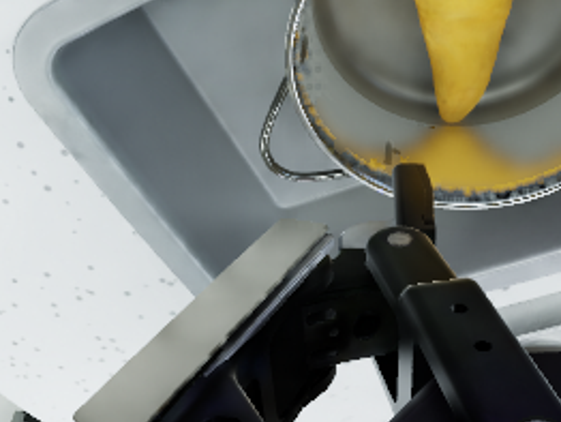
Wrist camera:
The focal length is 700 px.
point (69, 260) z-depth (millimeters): 298
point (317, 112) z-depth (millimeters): 249
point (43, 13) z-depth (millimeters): 212
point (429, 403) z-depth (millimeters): 89
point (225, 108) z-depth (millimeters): 317
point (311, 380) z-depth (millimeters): 125
